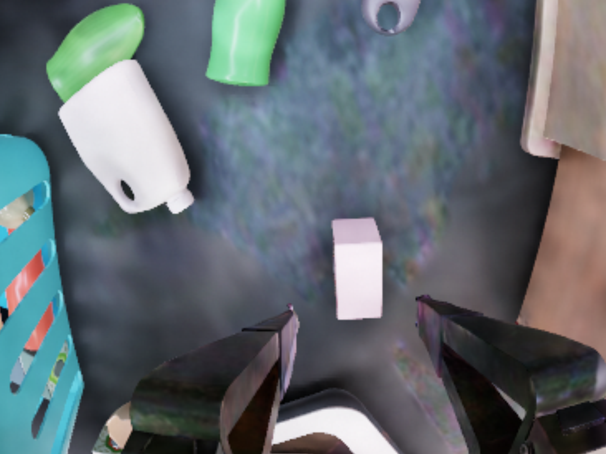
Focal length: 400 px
[request] gripper has to go left to reach the white plastic container at 113,120?
[reply] Yes
[request] Should you shift left or right to be lined up with pixel 211,313? Tell me briefly.
[reply] Pixel 211,313? left.
[request] Along the gripper's forward direction, how far do the fingertips have left to the small white block at 358,255? Measure in centimetres. No need to be exact. Tell me briefly.
[reply] The small white block at 358,255: 2 cm.
[request] how far is the hand from pixel 467,265 at the finger tips
Measure in centimetres. No need to be exact. Tell me briefly.
[reply] Estimated at 8 cm.
[request] How much approach distance remains between the fingertips and the white plastic container at 113,120? Measure in centimetres. No need to be exact. Tell me briefly.
[reply] I'd say 2 cm.
[request] vertical distance from gripper axis to the white plastic container at 113,120 (gripper frame)? Measure in centimetres. No need to be exact. Tell me briefly.
[reply] Looks like 7 cm up.
[request] Please estimate how far pixel 211,313 lies ahead of the gripper tips along its pointing axis. Measure in centimetres. No need to be exact. Tell me briefly.
[reply] 5 cm forward.
